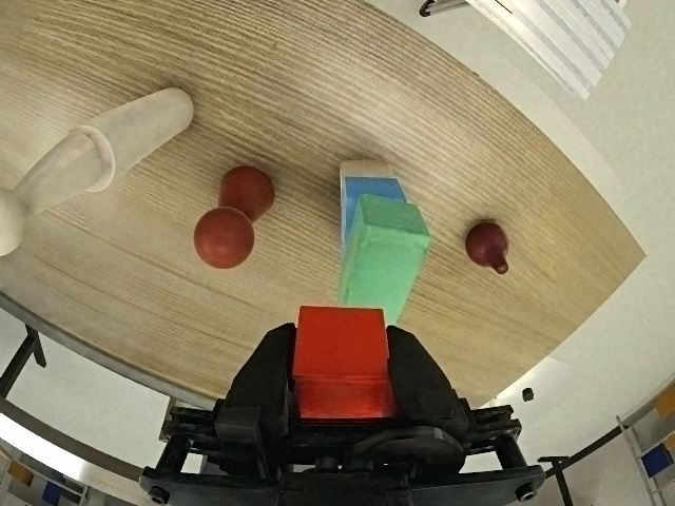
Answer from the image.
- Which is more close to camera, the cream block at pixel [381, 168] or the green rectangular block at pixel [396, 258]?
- Pretty sure it's the green rectangular block.
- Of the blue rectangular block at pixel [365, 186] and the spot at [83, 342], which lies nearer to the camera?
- The closer one is the blue rectangular block at pixel [365, 186].
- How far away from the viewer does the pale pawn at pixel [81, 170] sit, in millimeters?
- I'd say 96 mm.
